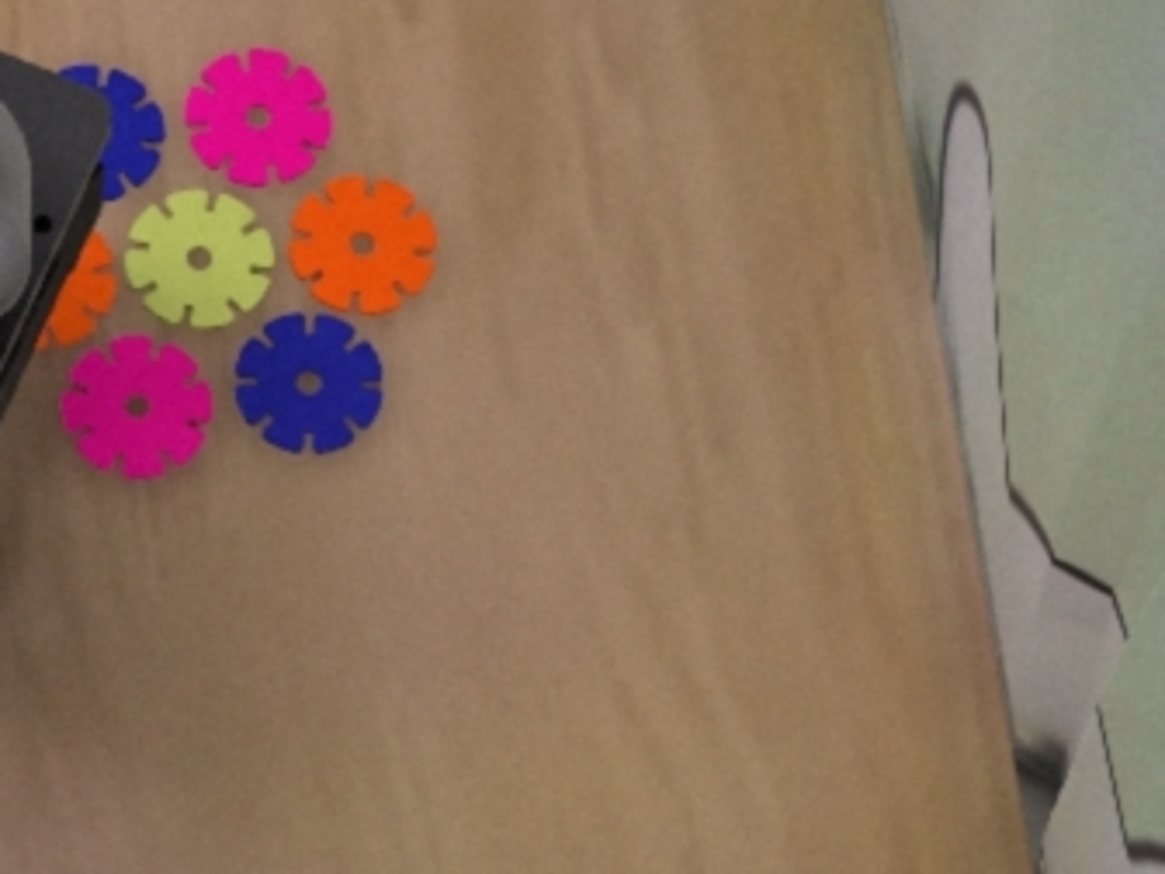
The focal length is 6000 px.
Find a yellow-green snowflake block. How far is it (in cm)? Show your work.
Position in the image: (258, 247)
Edges: (124, 260), (273, 260)
Size in the image = 273 - 124 = 149 px
True size: about 3.3 cm
Distance from the camera = focal length * true size / size in the image = 6000 * 3.3 / 149 = 132.9 cm
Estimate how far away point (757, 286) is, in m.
1.34
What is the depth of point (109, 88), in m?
1.34
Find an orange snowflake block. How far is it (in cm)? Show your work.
Position in the image: (376, 296)
Edges: (288, 246), (436, 246)
Size in the image = 436 - 288 = 148 px
True size: about 3.3 cm
Distance from the camera = focal length * true size / size in the image = 6000 * 3.3 / 148 = 133.8 cm
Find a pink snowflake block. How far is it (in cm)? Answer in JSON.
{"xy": [265, 154], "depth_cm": 133.9}
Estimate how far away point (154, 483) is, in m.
1.32
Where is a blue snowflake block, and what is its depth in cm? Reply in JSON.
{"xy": [341, 393], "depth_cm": 132.2}
